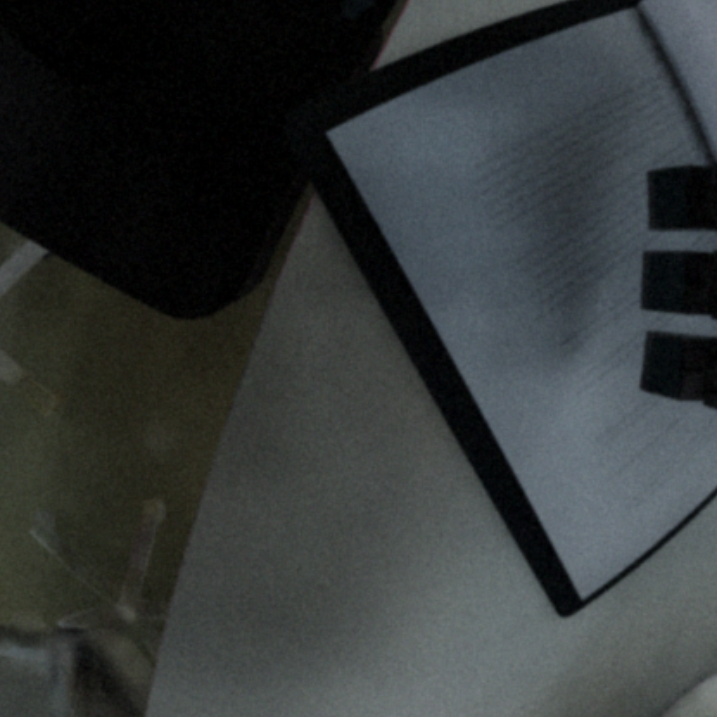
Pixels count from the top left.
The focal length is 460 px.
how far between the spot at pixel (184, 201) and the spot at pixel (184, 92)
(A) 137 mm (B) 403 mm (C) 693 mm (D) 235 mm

A

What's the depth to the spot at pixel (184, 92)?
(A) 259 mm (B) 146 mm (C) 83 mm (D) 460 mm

D

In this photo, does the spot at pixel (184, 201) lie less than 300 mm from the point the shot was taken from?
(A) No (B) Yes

A

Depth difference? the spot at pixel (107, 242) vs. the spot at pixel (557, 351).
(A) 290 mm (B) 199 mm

A

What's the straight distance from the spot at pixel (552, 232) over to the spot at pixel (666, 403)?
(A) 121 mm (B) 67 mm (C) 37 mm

A

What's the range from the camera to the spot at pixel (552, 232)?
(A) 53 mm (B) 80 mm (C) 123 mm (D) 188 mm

D

